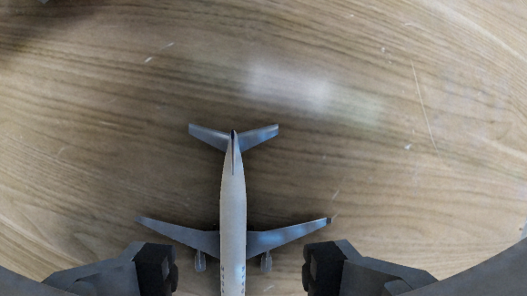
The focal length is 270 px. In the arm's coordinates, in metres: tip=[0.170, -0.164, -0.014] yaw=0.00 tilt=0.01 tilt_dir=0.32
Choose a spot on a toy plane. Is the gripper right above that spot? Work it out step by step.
Toy plane: pixel (238, 240)
Going straight down, the gripper lands at: (239, 211)
Offset right in the picture ≈ -0.001 m
Offset up in the picture ≈ -0.018 m
Picture right, in the arm's axes = (cos(yaw), sin(yaw)) = (cos(0.00), sin(0.00)) = (1.000, 0.000)
Picture up, in the arm's axes = (-sin(yaw), cos(yaw)) = (0.000, 1.000)
Move = offset right × picture right + offset up × picture up = -0.001 × (1.000, 0.000) + (-0.018) × (0.000, 1.000) = (-0.001, -0.018) m
Goal = tip + move = (0.170, -0.164) + (-0.001, -0.018) = (0.169, -0.182) m
Distance to move = √((-0.001)² + (-0.018)²) = 0.018 m
Lined up (within 0.02 m)? 0.018 < 0.02, so yes
